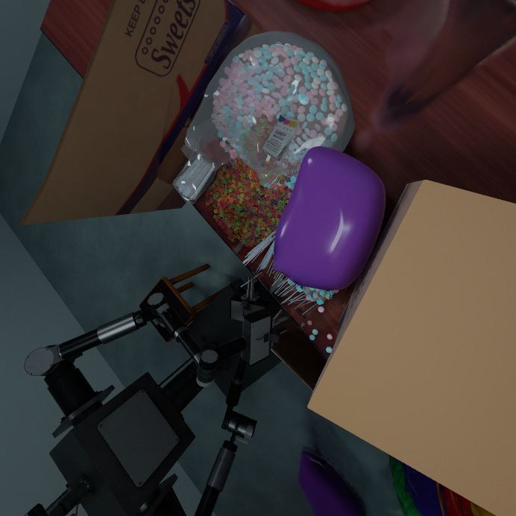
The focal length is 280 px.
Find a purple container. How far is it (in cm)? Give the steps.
Pixel: (349, 212)
Opposite edges: (306, 287), (355, 158)
Span in the image = √((355 − 306)² + (287 − 158)²) = 138 px
Real span ≈ 34.9 cm
Depth = focal length × real span / span in the image = 280 × 34.9 / 138 = 70.8 cm
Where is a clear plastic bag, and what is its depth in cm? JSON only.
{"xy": [326, 83], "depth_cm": 81.1}
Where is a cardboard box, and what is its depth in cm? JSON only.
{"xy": [470, 341], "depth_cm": 45.3}
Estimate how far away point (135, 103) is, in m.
0.82
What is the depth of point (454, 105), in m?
0.85
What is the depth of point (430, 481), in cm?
146.4
